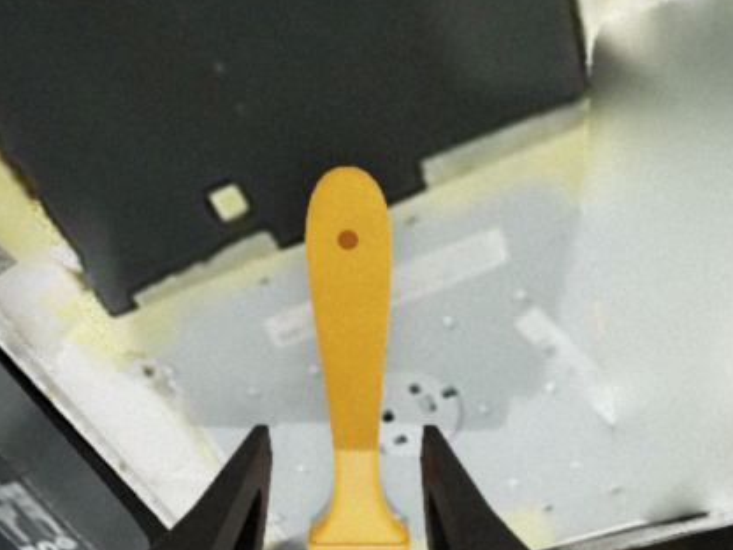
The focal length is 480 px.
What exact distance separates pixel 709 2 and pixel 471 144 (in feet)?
0.161

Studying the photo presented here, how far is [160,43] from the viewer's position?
0.308ft

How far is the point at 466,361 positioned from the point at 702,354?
2.37 inches

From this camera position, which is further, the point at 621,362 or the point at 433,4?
the point at 621,362

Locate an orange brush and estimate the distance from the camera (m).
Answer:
(354, 529), 0.141 m

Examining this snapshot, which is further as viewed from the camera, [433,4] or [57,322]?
[57,322]

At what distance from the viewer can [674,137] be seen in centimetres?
10.2

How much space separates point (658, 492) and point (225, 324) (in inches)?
5.39

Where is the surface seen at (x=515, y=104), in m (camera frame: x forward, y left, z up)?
(0.099, -0.030, 0.034)

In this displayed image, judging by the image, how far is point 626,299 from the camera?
0.385 feet

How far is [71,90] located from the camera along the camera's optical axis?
9.7cm

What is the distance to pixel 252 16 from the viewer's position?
3.63 inches

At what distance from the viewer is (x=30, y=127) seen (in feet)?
0.328

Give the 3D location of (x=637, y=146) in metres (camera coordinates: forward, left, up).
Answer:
(0.103, -0.057, 0.027)

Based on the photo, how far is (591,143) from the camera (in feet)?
0.336

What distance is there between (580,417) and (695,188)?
0.213ft

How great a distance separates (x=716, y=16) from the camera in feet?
0.305
